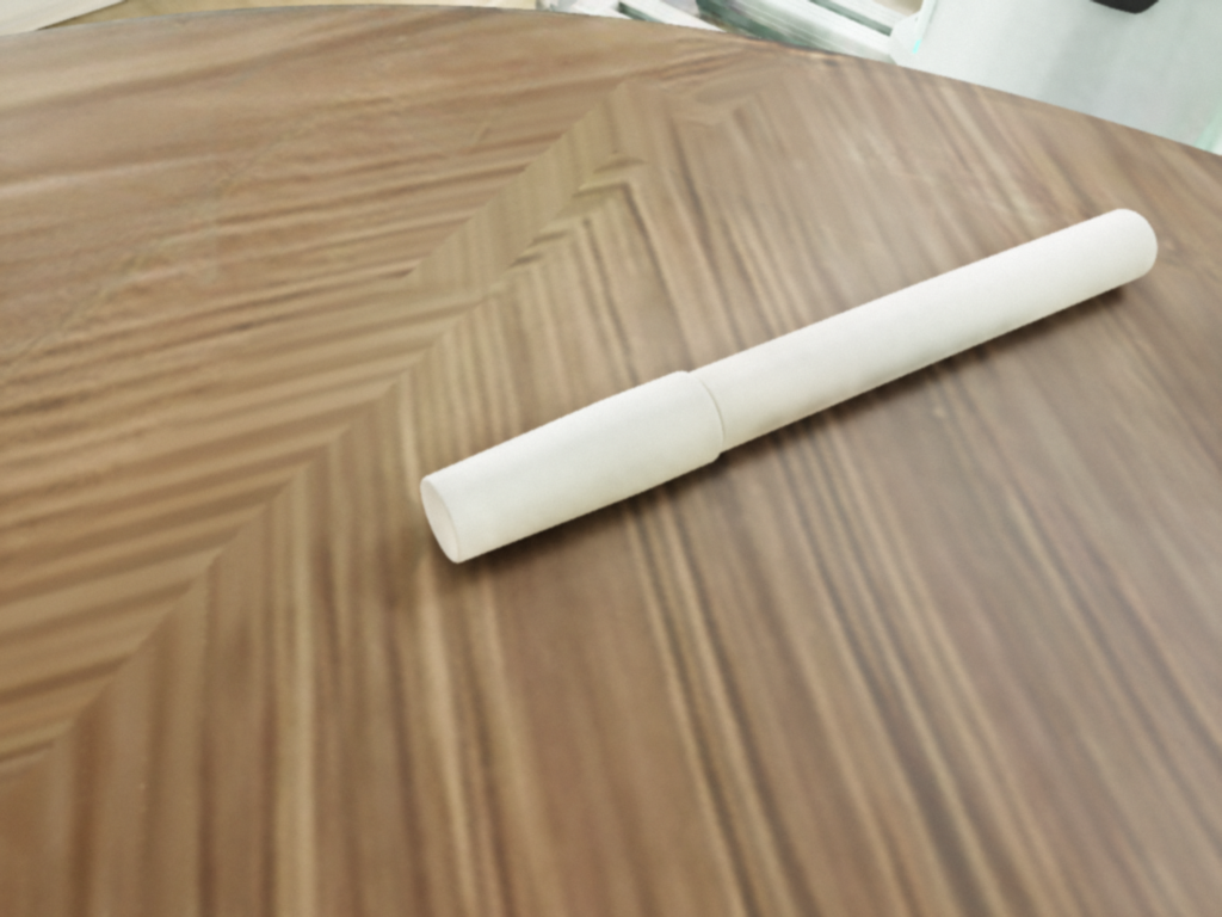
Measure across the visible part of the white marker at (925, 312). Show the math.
Actual size ~ 1.4 cm
Endpoints: (914, 285), (944, 358)
Size in pixels = sqrt((944 - 914)**2 + (358 - 285)**2) = 79 px
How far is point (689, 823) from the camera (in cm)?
14.8
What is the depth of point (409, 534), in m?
0.173
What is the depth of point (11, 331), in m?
0.192
